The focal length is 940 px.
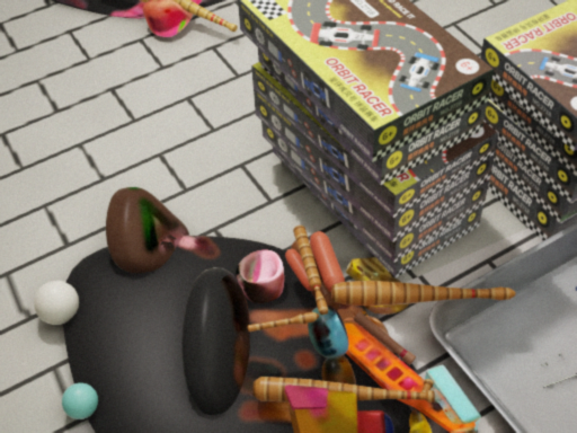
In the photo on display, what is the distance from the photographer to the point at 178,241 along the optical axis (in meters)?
1.028

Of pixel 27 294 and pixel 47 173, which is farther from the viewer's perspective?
pixel 47 173

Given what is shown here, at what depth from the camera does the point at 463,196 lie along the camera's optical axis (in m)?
0.972

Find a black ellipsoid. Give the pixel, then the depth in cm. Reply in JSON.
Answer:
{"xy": [216, 309], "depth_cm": 91.7}

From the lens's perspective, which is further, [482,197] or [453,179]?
[482,197]

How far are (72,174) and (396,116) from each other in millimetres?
458

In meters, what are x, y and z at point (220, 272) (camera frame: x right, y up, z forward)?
(-0.069, -0.057, 0.954)

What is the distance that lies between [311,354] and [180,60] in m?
0.486

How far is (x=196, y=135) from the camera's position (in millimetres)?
1151

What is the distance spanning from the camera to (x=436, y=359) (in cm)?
94.3

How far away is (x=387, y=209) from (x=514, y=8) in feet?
1.732

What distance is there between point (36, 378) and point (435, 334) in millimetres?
400

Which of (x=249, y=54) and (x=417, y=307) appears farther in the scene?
(x=249, y=54)

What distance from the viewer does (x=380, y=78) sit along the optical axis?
0.856 meters

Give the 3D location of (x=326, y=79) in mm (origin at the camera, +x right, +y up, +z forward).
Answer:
(35, 125, 857)

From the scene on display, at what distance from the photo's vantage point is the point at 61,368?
947 millimetres

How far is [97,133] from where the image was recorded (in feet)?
3.796

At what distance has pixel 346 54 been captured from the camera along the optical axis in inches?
34.56
